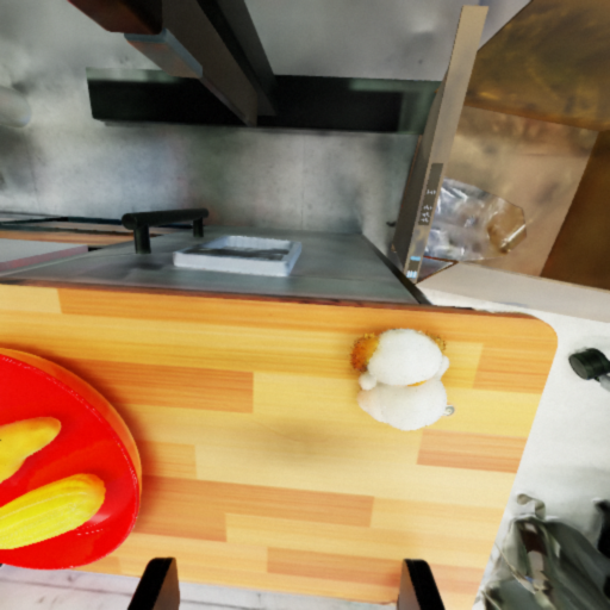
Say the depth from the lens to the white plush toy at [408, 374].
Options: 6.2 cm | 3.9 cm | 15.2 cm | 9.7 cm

15.2 cm

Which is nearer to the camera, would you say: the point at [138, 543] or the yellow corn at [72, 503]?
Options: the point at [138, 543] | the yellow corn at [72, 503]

the yellow corn at [72, 503]

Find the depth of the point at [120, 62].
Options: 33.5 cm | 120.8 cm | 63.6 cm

63.6 cm

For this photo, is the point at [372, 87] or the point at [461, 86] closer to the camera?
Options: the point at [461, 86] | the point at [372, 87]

the point at [461, 86]

